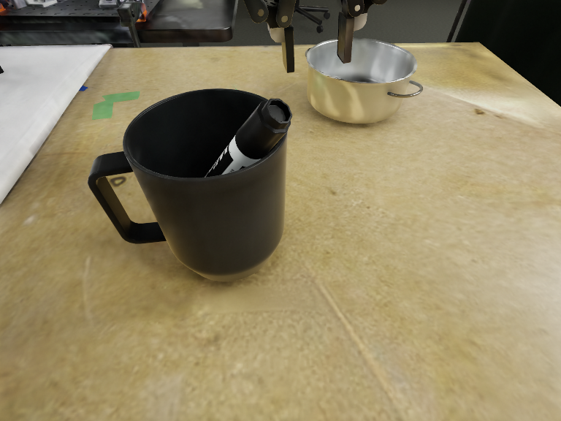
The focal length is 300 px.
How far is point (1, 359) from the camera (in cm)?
17.9
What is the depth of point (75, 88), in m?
0.386
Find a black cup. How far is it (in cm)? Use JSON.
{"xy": [247, 221], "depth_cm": 15.8}
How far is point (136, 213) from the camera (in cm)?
25.5
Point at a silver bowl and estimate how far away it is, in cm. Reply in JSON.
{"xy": [378, 89], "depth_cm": 30.6}
